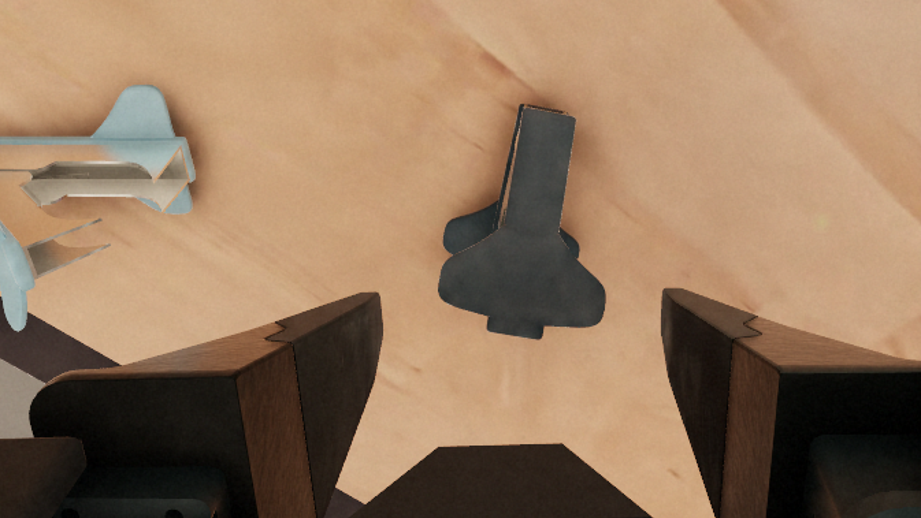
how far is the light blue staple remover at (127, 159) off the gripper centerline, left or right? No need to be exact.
left 9 centimeters
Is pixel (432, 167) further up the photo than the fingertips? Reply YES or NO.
YES
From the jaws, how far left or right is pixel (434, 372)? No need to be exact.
left 3 centimeters
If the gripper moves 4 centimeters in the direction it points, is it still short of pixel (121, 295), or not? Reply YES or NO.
YES
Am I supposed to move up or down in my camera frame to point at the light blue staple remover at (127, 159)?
up
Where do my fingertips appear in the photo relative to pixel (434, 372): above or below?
above
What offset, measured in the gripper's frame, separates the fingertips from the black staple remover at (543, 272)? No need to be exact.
right 0 centimeters, up 0 centimeters, forward 1 centimeter
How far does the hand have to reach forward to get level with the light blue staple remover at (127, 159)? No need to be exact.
~3 centimeters
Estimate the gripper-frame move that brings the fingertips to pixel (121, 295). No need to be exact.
left 11 centimeters, down 3 centimeters, forward 5 centimeters
